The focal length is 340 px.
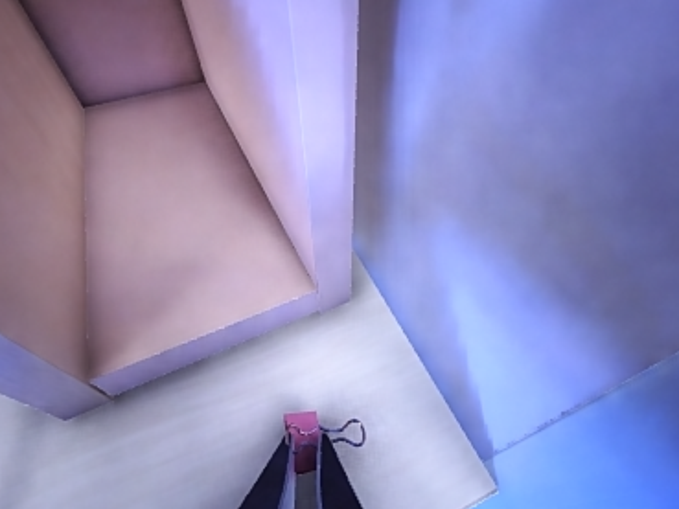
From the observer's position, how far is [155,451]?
11.0 cm

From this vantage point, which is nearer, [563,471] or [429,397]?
[563,471]

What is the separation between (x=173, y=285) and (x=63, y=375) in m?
0.043

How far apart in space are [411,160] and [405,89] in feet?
0.060

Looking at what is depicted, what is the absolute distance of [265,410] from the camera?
0.389 ft

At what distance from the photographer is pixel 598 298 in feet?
0.187

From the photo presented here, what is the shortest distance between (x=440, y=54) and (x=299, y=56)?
0.030 meters

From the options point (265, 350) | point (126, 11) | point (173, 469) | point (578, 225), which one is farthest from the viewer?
point (126, 11)

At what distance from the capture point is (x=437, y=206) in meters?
0.092

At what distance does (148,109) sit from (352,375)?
208 millimetres

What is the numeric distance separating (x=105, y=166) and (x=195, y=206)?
0.214 ft

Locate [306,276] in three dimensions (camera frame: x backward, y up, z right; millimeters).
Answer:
(-132, -9, -13)

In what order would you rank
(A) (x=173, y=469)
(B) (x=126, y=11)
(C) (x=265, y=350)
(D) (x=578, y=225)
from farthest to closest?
(B) (x=126, y=11) > (C) (x=265, y=350) > (A) (x=173, y=469) > (D) (x=578, y=225)

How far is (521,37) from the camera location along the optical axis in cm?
5.5

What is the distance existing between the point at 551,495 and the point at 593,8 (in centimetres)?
9.8

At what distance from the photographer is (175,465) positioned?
10.8 centimetres

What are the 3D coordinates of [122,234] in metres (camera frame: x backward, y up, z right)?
(-0.148, 0.009, -0.095)

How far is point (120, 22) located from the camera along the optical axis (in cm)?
20.2

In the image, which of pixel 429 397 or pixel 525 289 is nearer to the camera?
pixel 525 289

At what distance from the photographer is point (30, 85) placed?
15.2 centimetres

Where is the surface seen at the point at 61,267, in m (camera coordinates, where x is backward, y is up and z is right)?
(-0.119, -0.005, -0.098)

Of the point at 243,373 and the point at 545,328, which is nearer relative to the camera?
the point at 545,328

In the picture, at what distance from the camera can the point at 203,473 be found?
0.106m
